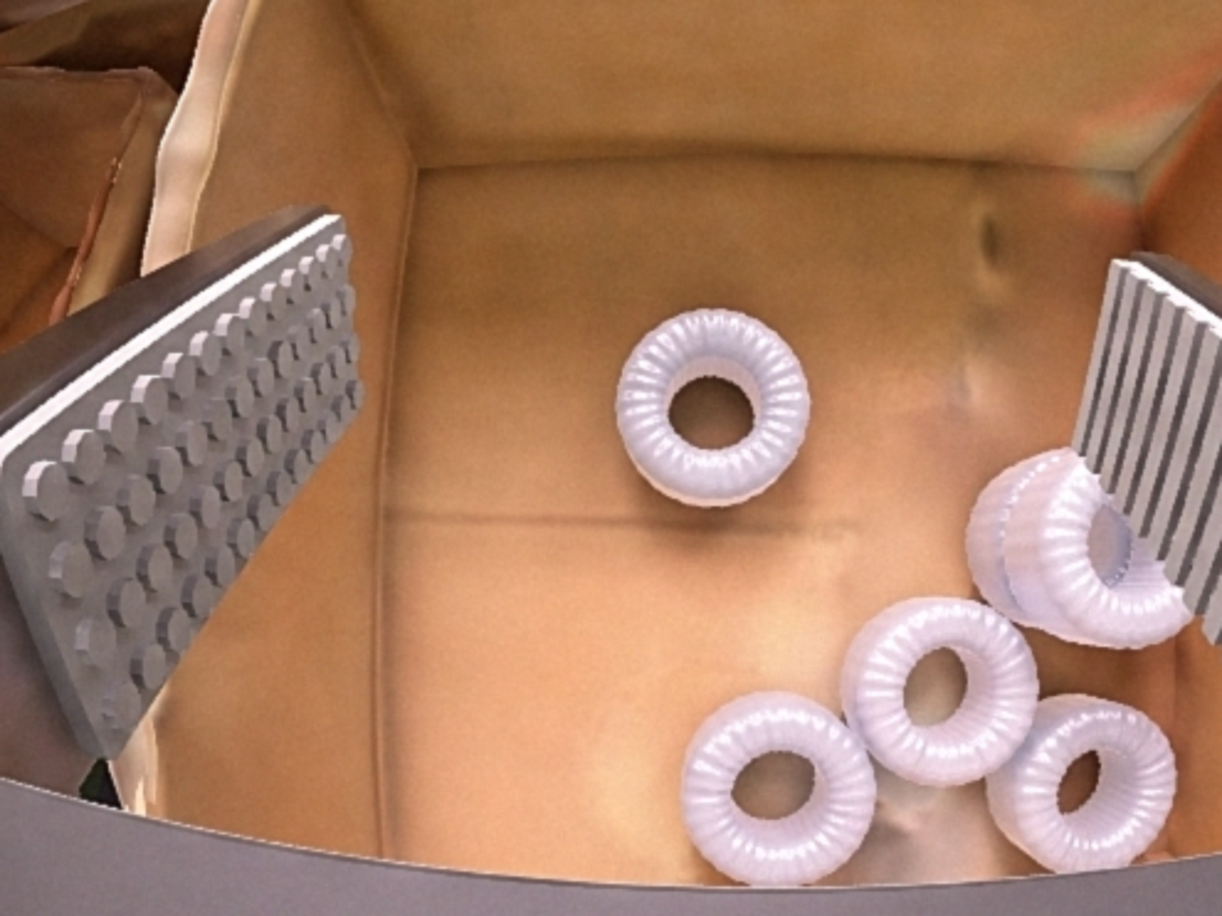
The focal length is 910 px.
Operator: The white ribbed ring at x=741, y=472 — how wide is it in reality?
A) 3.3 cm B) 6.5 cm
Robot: B)
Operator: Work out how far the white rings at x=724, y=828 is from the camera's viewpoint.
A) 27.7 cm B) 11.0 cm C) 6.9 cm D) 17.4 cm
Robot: A)
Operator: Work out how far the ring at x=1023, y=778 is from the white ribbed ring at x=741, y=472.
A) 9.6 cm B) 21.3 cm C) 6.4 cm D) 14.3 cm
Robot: D)
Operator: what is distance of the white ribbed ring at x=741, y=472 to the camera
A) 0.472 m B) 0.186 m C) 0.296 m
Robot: C)
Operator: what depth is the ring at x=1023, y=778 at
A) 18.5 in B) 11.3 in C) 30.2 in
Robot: B)
